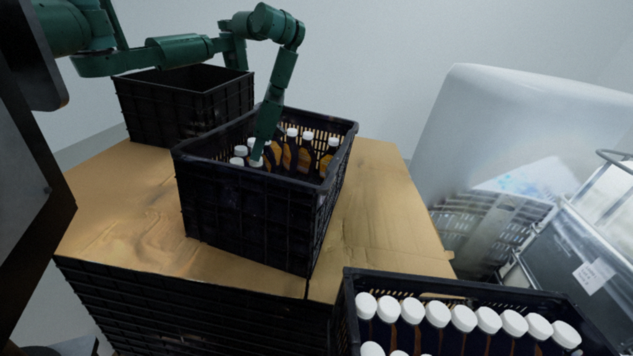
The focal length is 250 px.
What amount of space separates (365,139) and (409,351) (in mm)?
1099

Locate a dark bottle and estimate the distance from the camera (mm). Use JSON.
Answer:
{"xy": [290, 150], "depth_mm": 891}

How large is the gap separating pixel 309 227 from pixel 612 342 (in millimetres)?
1180

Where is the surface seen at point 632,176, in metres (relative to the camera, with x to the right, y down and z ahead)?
(1.211, -0.006, 0.947)

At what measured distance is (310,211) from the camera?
0.488m

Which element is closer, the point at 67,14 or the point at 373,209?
the point at 67,14

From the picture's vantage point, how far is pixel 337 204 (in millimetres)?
853

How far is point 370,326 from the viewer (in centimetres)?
43.1

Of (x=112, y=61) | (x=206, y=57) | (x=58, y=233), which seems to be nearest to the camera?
(x=58, y=233)

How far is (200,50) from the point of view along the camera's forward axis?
1.943 feet

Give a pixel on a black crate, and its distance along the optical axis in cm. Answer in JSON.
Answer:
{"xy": [273, 227], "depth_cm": 53.9}

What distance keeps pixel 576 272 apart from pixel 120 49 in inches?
66.30

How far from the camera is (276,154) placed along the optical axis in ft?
3.059

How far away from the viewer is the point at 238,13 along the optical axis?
58.8 cm

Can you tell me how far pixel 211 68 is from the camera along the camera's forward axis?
1.256 m

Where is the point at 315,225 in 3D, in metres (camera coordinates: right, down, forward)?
(-0.002, 0.100, 0.520)

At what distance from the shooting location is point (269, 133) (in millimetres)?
565

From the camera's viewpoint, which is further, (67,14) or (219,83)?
(219,83)

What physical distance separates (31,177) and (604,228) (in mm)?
1625
